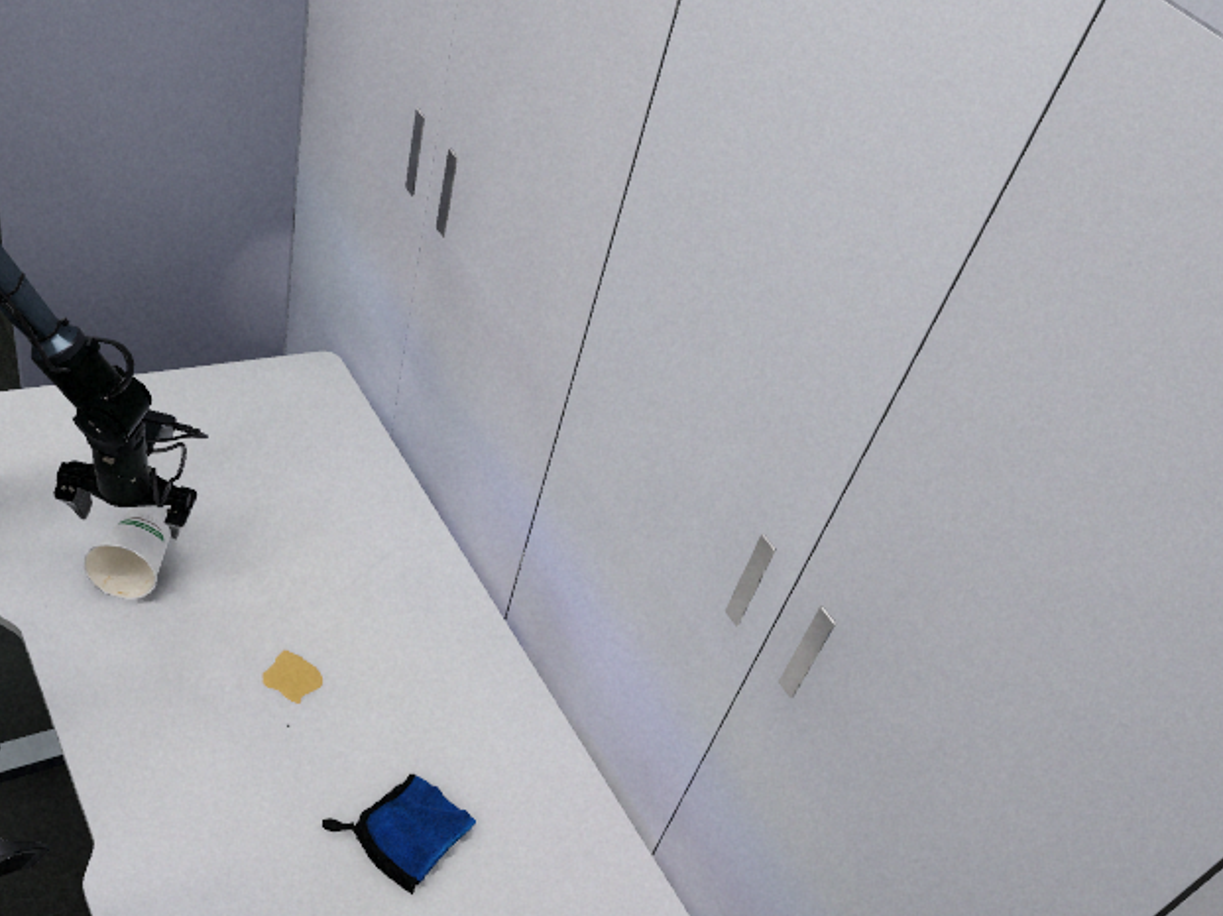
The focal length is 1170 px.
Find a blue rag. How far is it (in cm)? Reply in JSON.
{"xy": [400, 852], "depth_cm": 134.6}
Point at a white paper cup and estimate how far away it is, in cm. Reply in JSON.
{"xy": [132, 567], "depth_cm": 153.1}
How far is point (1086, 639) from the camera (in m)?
0.877
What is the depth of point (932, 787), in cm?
104.8
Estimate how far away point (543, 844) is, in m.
1.425
